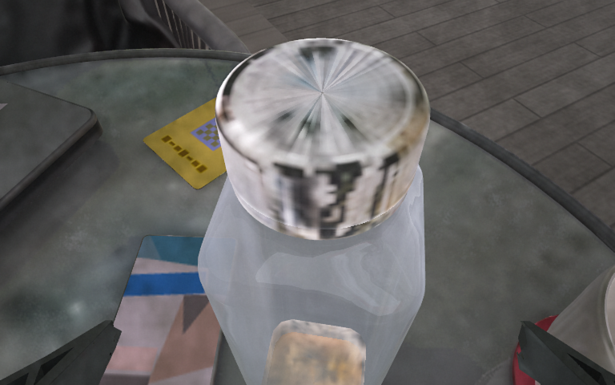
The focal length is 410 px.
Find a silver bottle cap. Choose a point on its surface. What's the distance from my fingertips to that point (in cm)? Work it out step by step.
Where the fingertips would meet: pixel (317, 350), depth ≈ 8.6 cm
Silver bottle cap: pixel (308, 185), depth ≈ 6.0 cm
Forward = object depth − fingertip depth = 6.0 − 8.6 = -2.6 cm
Right of the fingertips ≈ -0.2 cm
Down from the fingertips ≈ -3.4 cm
Straight-line distance = √(forward² + right² + down²) = √((-2.6)² + (-0.2)² + (-3.4)²) = 4.3 cm
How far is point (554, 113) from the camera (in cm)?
149.6
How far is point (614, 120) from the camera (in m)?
1.476
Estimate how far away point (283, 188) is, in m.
0.062
